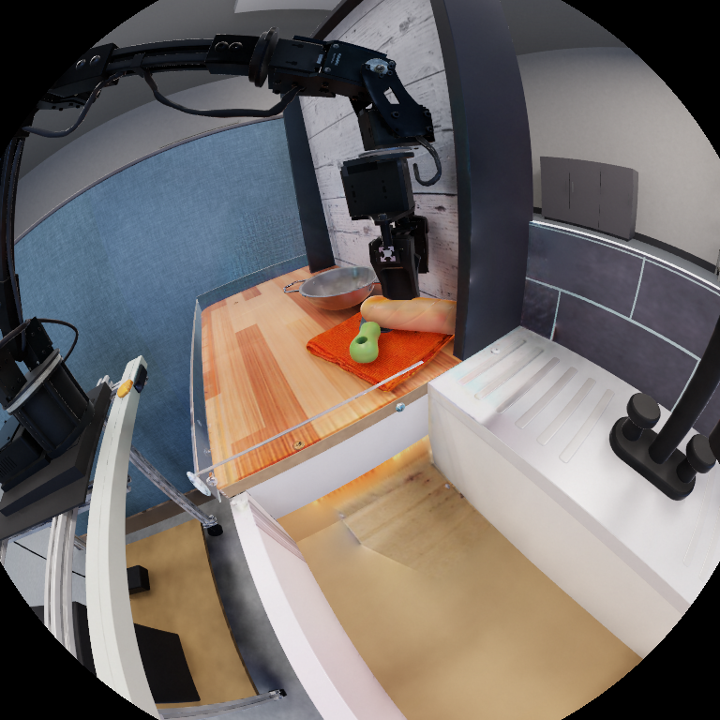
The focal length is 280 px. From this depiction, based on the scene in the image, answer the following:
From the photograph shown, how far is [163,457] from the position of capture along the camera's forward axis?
1.837 ft

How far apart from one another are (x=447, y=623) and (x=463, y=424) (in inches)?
6.08

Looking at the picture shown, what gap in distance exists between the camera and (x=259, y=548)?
13.0 centimetres

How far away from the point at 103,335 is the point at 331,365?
0.513 meters

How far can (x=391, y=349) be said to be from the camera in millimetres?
235

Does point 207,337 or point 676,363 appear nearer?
point 676,363

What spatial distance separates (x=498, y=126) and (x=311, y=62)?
0.427ft

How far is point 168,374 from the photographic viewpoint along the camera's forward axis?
50.5 cm

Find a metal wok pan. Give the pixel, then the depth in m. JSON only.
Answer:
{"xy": [353, 284], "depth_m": 0.362}

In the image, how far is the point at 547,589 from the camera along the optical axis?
131mm

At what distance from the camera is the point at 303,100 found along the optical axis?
0.300m

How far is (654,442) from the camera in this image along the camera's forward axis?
0.095 metres

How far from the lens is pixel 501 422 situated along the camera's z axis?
160mm

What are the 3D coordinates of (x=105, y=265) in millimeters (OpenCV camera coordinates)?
(-474, -176, 358)

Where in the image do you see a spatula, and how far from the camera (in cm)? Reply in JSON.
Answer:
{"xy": [367, 342], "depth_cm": 21.4}

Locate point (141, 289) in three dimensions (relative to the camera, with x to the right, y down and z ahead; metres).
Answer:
(-0.414, -0.134, 0.415)

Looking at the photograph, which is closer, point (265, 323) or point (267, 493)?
point (267, 493)

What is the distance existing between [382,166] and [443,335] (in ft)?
0.472

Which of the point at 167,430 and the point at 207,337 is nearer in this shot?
the point at 207,337
